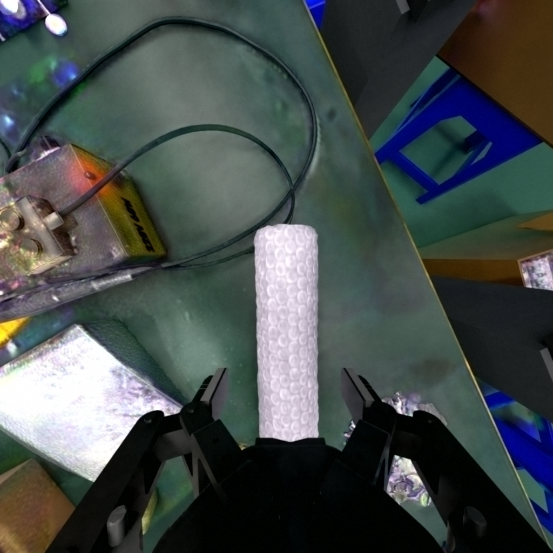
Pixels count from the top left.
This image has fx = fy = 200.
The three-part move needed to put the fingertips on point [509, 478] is 13 inches to the right, 8 inches down and 4 inches forward.
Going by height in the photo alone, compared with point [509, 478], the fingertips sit higher.
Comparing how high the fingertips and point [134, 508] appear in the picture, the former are higher.
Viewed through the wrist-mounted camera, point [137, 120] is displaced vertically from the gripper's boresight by 10 inches up.
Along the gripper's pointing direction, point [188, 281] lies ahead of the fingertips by 4 inches.
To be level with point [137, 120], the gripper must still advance 4 inches.
